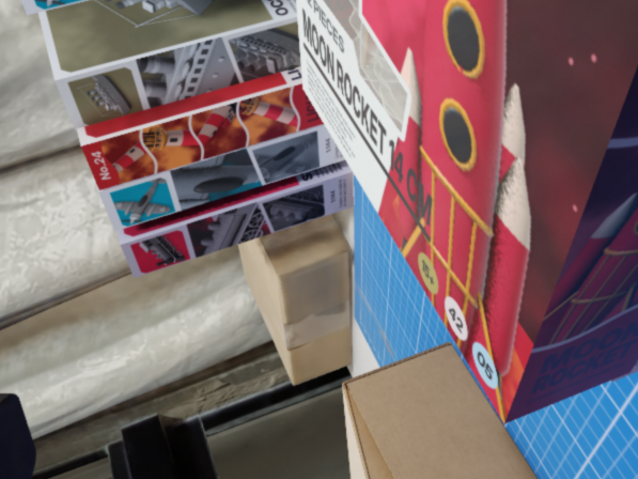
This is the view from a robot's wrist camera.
Input: Need to know the nearer one: the taped brown cardboard box seen at column 306, row 282 or the teal figure box seen at column 233, row 165.
Output: The teal figure box.
Input: Need to know the nearer one: point column 625, row 267 or the red orange figure box seen at column 182, row 132.
Output: Point column 625, row 267.
Input: Need to know the nearer one: point column 201, row 74 or point column 611, row 477.
Output: Point column 611, row 477.
